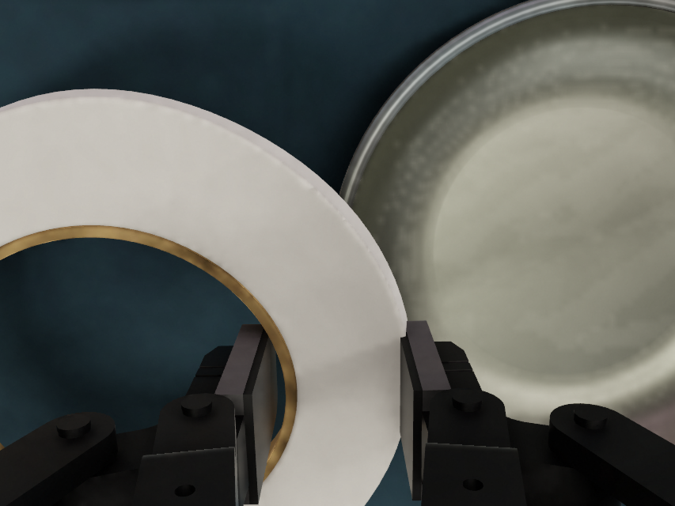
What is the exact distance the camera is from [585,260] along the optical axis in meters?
0.201

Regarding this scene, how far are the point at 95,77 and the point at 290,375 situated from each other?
99 millimetres

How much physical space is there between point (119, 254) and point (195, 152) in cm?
7.7

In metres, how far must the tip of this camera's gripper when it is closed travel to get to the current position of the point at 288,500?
0.030

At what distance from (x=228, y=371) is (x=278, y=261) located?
0.024 m

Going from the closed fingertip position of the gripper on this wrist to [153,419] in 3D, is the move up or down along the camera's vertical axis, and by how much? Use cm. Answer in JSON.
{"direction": "down", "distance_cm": 2.4}

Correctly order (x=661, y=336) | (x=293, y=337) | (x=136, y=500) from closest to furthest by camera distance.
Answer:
(x=136, y=500) → (x=293, y=337) → (x=661, y=336)

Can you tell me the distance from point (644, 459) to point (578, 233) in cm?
10.9

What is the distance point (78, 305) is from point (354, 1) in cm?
11.5

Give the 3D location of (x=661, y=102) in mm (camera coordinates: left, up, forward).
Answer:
(-86, 40, 189)

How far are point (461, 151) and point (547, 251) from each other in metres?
0.038

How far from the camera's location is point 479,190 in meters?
0.195

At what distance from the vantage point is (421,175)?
7.58 inches

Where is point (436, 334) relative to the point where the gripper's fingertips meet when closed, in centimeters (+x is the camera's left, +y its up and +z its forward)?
(-2.9, 0.3, 5.1)

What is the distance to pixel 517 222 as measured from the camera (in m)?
0.198

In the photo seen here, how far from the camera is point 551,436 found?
0.358ft

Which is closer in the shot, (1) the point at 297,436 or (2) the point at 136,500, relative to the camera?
(2) the point at 136,500

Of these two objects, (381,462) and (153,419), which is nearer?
(381,462)

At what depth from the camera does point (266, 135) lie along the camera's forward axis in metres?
0.193

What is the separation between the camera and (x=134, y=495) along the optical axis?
0.085m

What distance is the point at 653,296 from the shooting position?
8.02 inches

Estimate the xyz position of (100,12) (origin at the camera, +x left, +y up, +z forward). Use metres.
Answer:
(0.062, 0.063, 0.184)

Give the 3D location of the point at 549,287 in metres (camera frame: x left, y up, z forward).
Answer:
(-0.061, -0.010, 0.203)

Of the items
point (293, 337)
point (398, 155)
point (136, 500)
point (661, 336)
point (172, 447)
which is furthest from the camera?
point (661, 336)

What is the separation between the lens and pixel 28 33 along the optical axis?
185 millimetres

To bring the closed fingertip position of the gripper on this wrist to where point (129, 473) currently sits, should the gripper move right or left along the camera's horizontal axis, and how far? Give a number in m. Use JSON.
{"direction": "left", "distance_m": 0.031}
